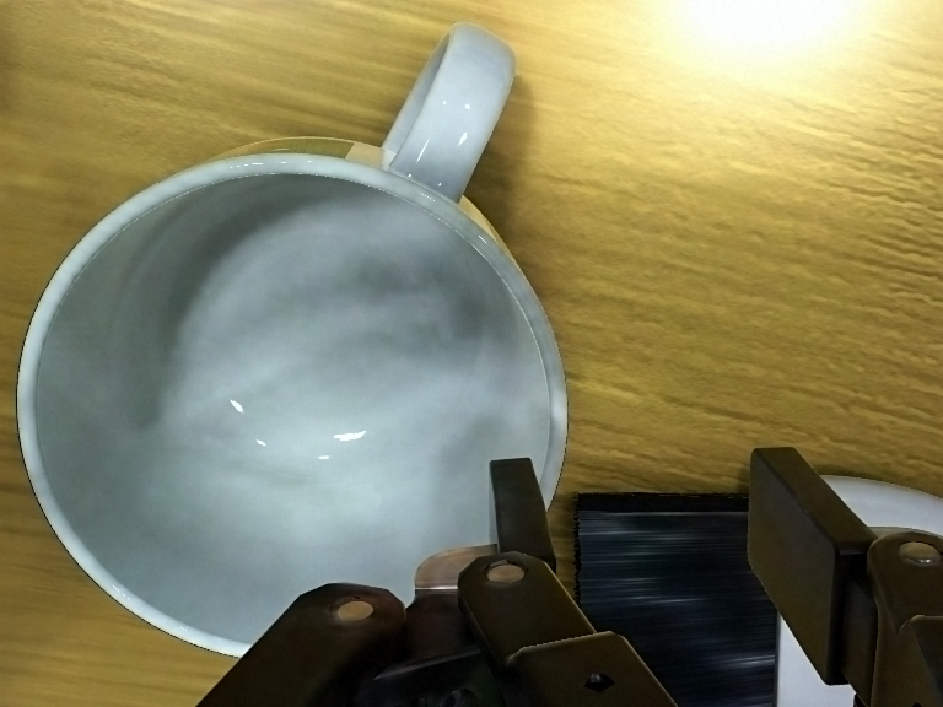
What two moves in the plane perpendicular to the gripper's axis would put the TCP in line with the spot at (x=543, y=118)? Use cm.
Go 0.2 centimetres left and 5.4 centimetres up.
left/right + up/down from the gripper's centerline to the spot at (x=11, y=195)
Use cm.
Adjust 15.5 centimetres left and 3.3 centimetres up.
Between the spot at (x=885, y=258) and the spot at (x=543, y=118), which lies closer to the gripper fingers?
Go with the spot at (x=543, y=118).
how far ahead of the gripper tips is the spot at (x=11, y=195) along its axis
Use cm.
Roughly 13.9 centimetres ahead of the tips.
